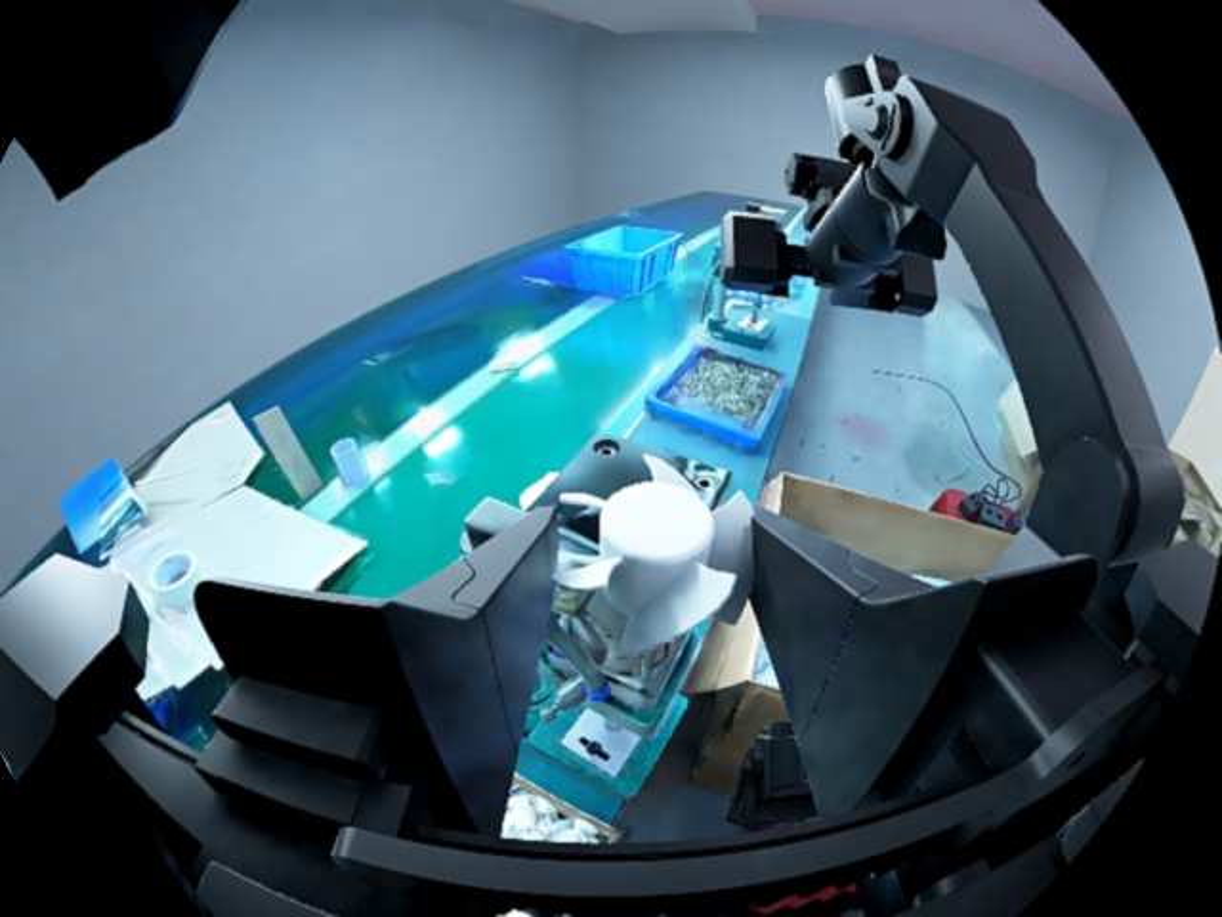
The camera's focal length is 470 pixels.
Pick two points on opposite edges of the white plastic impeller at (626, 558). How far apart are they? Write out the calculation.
True size ≈ 4.4 cm
Endpoints: (553, 581), (750, 522)
Size in the image = √((750 - 553)² + (581 - 522)²) = 206 px
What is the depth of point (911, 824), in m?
0.03
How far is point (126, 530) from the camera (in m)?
0.54
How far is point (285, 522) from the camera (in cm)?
62.6
